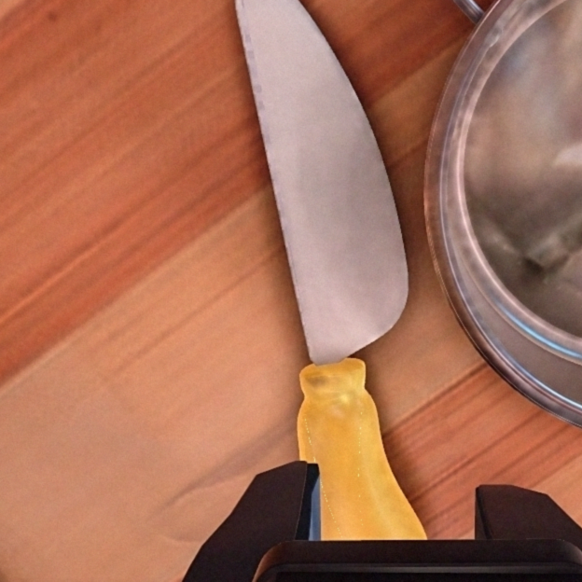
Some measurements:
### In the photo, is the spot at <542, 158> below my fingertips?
no

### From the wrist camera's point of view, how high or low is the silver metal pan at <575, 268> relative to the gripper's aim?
up 3.9 cm

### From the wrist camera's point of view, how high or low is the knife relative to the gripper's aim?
up 5.8 cm

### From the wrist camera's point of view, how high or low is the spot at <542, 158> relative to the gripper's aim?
up 6.3 cm

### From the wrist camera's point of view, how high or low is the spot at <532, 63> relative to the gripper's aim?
up 8.2 cm

